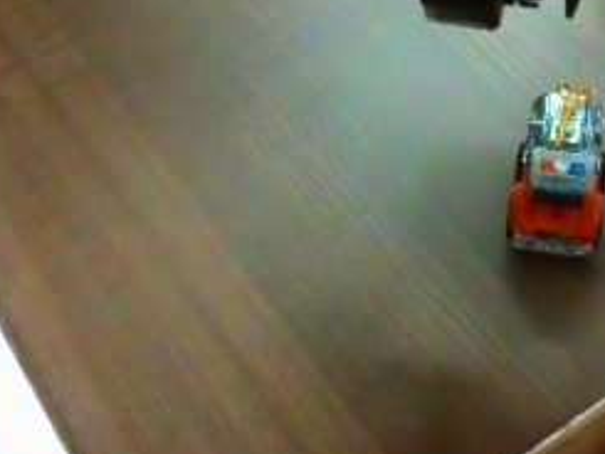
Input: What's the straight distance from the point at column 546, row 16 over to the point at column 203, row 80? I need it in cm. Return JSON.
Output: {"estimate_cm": 27.9}
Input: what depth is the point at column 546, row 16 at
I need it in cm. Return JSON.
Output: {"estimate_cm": 74.2}
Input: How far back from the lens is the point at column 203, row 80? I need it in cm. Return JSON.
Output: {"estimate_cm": 75.0}
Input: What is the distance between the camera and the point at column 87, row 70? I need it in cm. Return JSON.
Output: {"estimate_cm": 77.1}
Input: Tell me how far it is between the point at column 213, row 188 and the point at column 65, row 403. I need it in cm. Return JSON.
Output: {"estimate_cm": 17.4}
